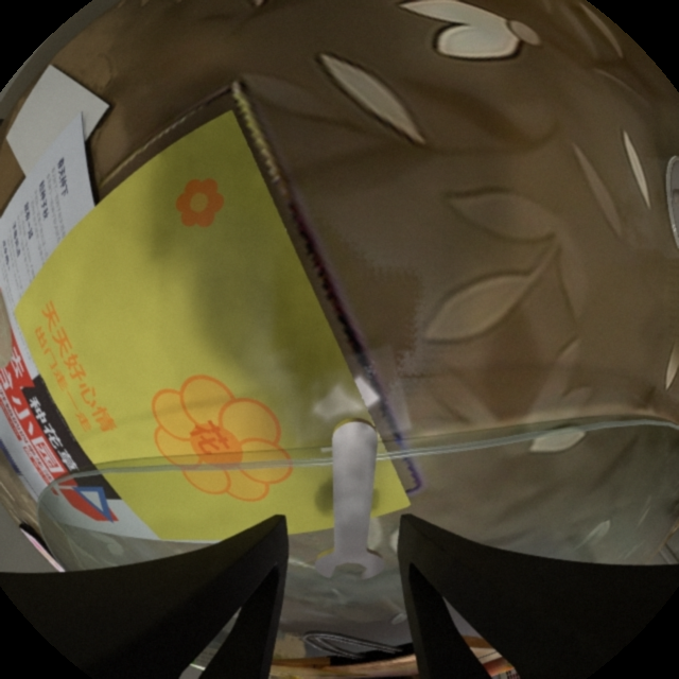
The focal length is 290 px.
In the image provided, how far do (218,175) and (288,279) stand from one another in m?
0.038

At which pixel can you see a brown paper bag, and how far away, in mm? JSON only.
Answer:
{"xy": [390, 658], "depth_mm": 124}

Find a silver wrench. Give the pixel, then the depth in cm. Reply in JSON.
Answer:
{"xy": [350, 532], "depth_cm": 7.5}

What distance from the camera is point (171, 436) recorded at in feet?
0.316

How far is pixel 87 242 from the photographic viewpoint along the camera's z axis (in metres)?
0.073

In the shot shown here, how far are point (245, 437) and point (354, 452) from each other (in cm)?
4.8

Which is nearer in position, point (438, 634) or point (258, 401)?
point (438, 634)

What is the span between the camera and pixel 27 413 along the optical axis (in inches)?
4.07

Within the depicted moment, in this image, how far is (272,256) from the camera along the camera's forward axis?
77 millimetres

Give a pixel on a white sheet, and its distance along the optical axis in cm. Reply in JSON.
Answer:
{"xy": [91, 124], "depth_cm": 6.0}

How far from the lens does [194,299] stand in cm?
8.1

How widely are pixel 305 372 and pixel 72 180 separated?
120 mm

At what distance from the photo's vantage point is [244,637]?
35 millimetres

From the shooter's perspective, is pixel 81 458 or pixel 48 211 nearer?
pixel 48 211

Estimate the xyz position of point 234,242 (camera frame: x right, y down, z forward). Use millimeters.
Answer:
(-30, -28, 76)

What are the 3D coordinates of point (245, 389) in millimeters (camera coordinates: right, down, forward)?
(-30, 16, 89)

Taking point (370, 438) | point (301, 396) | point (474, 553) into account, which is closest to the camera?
point (474, 553)

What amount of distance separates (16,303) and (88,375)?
0.071m

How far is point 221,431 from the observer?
0.310 feet

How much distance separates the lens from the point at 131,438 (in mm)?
98
